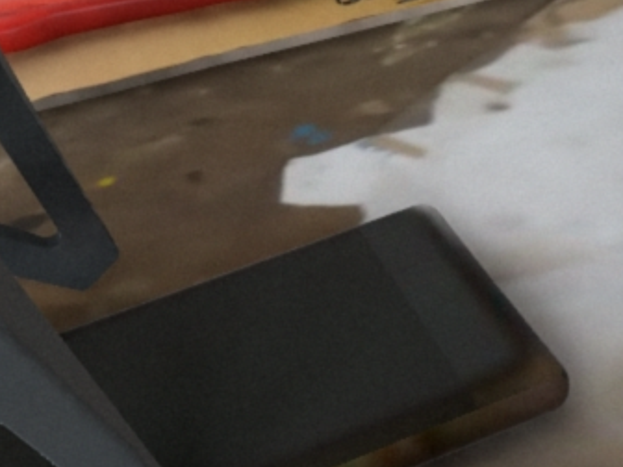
From the lens, the spot at (165, 119) is about 38.1 cm away.
The nearer to the camera, of the spot at (547, 332) and the spot at (573, 151), is the spot at (547, 332).
Going straight from the spot at (165, 119) to the spot at (308, 319) covers 15.1 cm.
The spot at (56, 115) sits 40.1 cm from the camera.
The estimated depth of the spot at (266, 88) from the camera is 38.5 cm.
The distance between the lens and the spot at (364, 286) is 25.8 cm.
